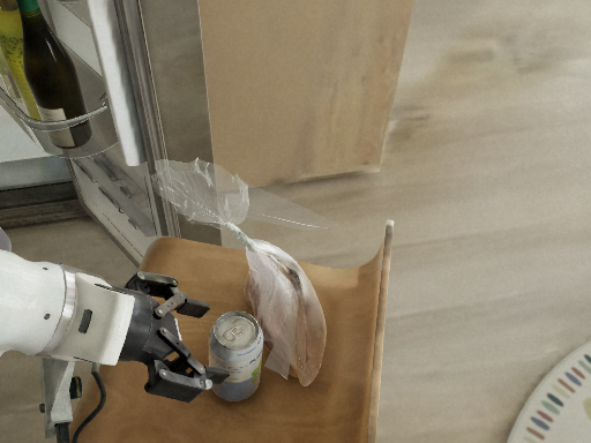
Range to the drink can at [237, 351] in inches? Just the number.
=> 28.1
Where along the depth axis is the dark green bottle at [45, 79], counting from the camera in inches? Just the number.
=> 35.9
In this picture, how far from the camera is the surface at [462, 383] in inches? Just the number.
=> 57.7
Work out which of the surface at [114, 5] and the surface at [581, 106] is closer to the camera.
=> surface at [114, 5]
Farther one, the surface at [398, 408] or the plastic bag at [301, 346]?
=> surface at [398, 408]
